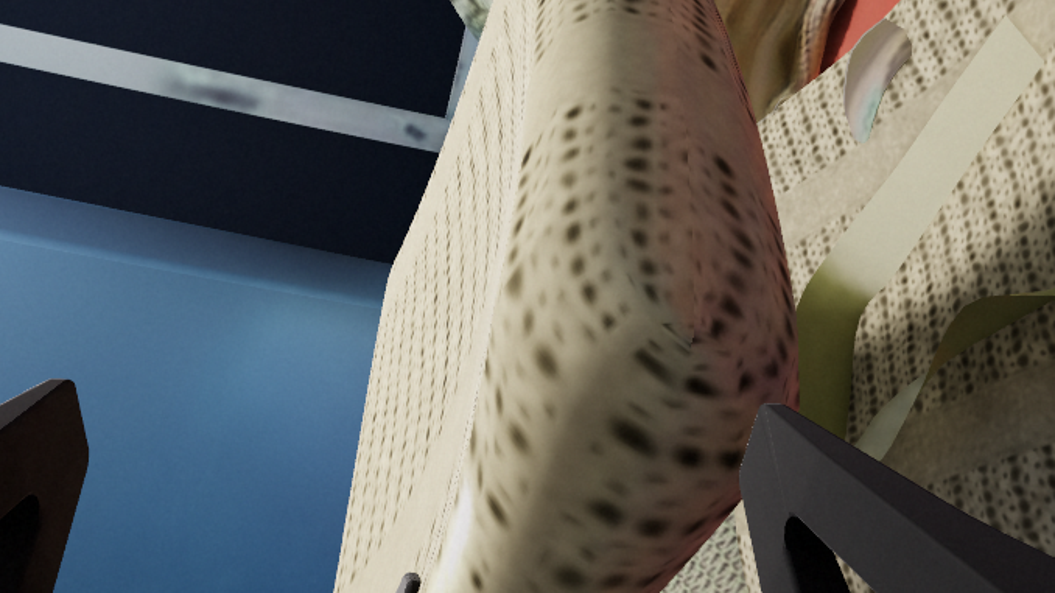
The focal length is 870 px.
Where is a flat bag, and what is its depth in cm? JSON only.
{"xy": [864, 95], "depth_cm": 56.5}
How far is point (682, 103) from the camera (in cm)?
17.7
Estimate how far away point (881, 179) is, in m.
0.556
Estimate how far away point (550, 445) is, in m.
0.149
